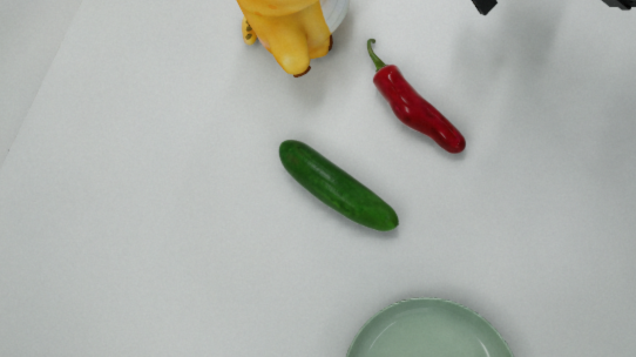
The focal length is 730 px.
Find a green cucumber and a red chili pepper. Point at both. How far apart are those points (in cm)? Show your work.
Green cucumber: pixel (324, 172), depth ≈ 85.7 cm
Red chili pepper: pixel (392, 82), depth ≈ 86.7 cm
Offset in the image plane ≈ 13.2 cm
Depth offset = 86.7 - 85.7 = 1.0 cm
Total distance = sqrt(offset in the image plane^2 + depth offset^2) = sqrt(13.2^2 + 1.0^2) = 13.2 cm
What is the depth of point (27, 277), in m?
0.936
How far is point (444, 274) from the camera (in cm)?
85.7
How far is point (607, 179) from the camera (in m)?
0.851
